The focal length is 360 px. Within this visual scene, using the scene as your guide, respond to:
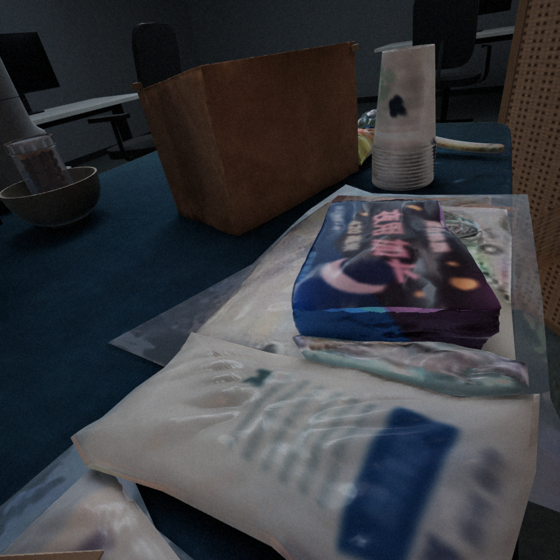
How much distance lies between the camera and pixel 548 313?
3.745ft

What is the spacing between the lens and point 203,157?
366mm

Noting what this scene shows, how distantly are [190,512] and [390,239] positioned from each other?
191 millimetres

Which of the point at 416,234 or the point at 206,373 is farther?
the point at 416,234

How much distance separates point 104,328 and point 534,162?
1.25 meters

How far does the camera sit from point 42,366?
25.8 centimetres

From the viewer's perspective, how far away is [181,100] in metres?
0.34

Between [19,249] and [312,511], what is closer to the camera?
[312,511]

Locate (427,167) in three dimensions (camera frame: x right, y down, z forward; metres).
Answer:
(0.173, -0.132, 0.422)

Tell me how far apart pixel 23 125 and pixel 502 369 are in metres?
0.74

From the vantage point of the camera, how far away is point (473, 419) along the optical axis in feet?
0.51

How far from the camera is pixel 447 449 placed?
0.469 ft

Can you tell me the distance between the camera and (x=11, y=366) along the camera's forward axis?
0.862ft

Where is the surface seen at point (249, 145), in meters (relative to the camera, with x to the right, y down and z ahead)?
(-0.031, -0.135, 0.364)

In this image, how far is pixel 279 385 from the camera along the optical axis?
18.0 centimetres

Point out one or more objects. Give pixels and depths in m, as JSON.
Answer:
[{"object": "box", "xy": [266, 157], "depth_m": 0.384}, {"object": "white paper cups", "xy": [409, 110], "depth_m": 0.389}]

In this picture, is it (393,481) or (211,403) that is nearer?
(393,481)

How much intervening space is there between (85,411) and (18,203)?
34.1 centimetres
